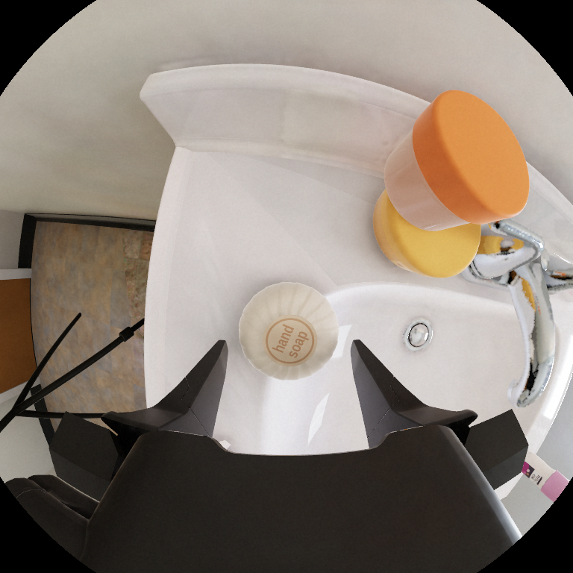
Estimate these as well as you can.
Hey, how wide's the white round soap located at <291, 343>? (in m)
Probably around 0.056 metres.
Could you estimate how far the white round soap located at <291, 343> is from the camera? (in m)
The camera is 0.125 metres from the white round soap located at <291, 343>.
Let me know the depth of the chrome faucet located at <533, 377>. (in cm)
9.5 centimetres, roughly.
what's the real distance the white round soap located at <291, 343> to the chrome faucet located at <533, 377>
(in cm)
About 18.3 centimetres, straight-line.
